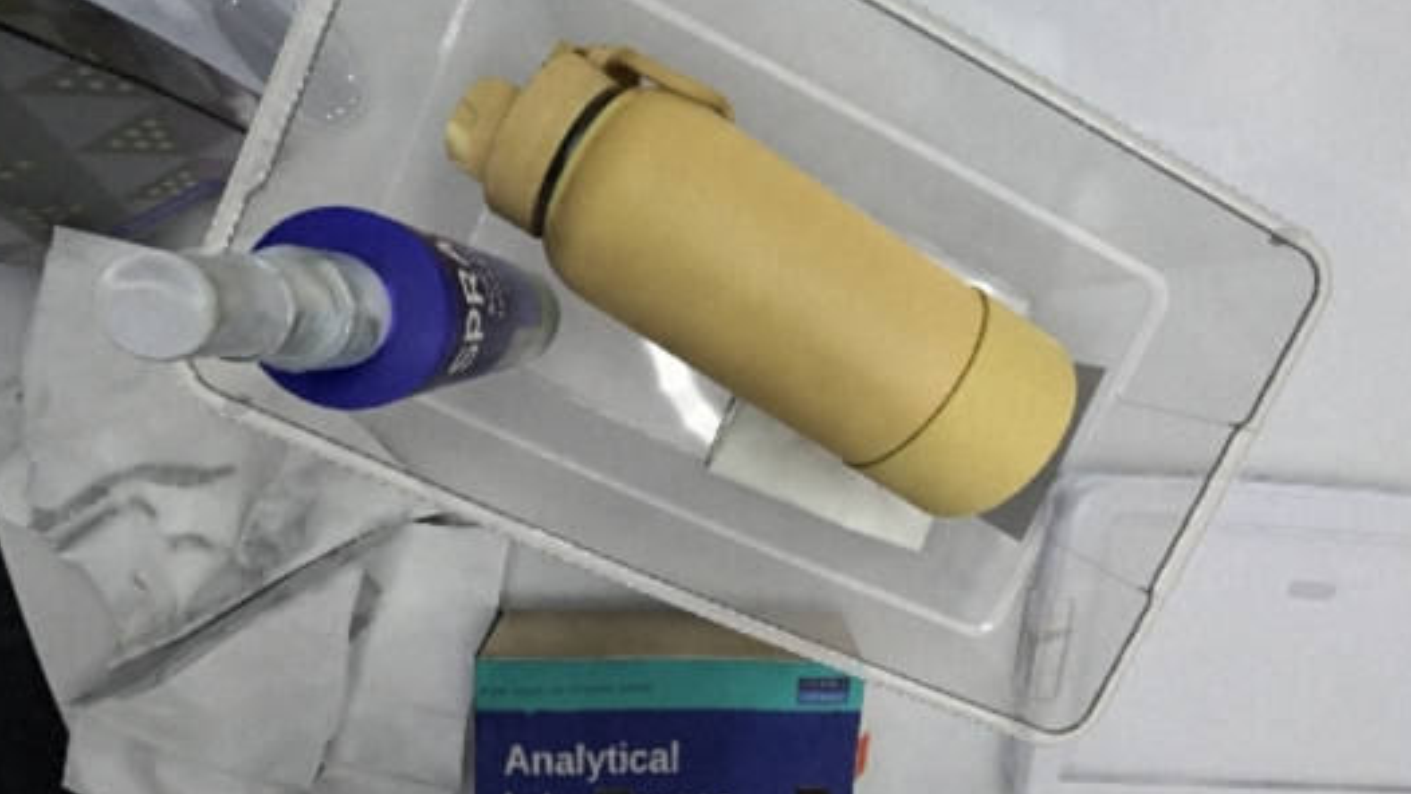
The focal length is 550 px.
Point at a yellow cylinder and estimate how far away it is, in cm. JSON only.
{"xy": [832, 323], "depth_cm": 19.3}
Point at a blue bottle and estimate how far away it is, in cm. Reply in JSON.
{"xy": [452, 309], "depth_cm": 14.1}
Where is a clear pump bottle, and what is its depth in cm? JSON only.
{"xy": [218, 14], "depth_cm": 18.1}
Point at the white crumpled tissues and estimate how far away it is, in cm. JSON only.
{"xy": [379, 722], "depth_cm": 27.9}
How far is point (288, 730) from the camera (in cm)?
25.8
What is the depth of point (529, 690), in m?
0.254
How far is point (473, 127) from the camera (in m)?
0.204
